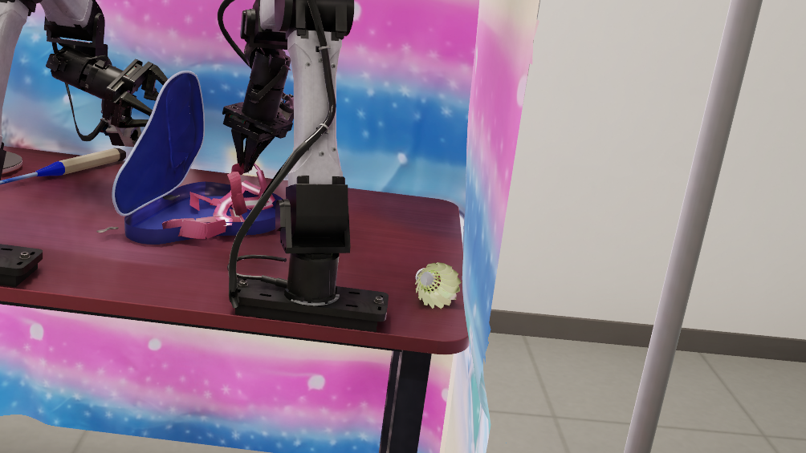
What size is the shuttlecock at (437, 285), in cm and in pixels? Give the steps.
Actual span ~ 6.1 cm
Endpoints: (437, 262), (437, 307)
Span in the image = 307 - 262 = 45 px
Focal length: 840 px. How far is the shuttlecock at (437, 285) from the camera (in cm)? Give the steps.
Distance = focal length * actual span / span in the image = 840 * 6.1 / 45 = 113.9 cm
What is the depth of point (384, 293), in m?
1.113
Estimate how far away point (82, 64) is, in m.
1.355
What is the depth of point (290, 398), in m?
1.787
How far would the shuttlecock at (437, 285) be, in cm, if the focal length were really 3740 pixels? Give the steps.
Distance = focal length * actual span / span in the image = 3740 * 6.1 / 45 = 507.0 cm
